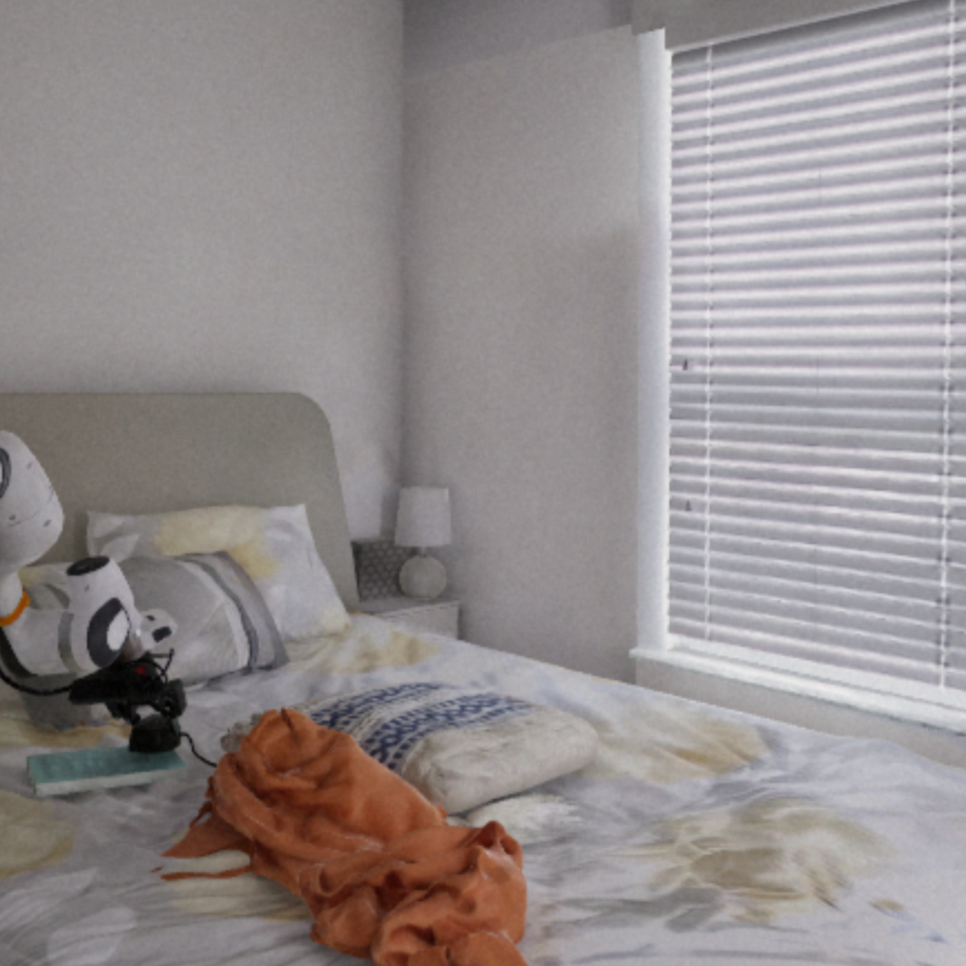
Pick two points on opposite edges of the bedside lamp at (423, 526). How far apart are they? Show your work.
Real span ~ 33.3 cm
Edge pixels: (423, 486), (423, 599)
Apparent span = 599 - 486 = 113 px
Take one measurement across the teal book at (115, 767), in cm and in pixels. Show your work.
Real span ~ 23.9 cm
Edge pixels: (29, 776), (182, 761)
Apparent span = sqrt((182 - 29)**2 + (776 - 761)**2) = 154 px
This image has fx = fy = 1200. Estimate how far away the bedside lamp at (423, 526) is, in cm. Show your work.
Distance from the camera = focal length * real span / apparent span = 1200 * 33.3 / 113 = 353.6 cm
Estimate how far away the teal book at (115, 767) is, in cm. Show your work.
Distance from the camera = focal length * real span / apparent span = 1200 * 23.9 / 154 = 186.2 cm
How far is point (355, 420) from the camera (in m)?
3.631
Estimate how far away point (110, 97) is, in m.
3.024
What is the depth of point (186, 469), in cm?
303.4
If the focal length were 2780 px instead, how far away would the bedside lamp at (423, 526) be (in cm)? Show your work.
Distance from the camera = focal length * real span / apparent span = 2780 * 33.3 / 113 = 819.2 cm
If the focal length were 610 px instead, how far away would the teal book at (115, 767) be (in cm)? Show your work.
Distance from the camera = focal length * real span / apparent span = 610 * 23.9 / 154 = 94.7 cm
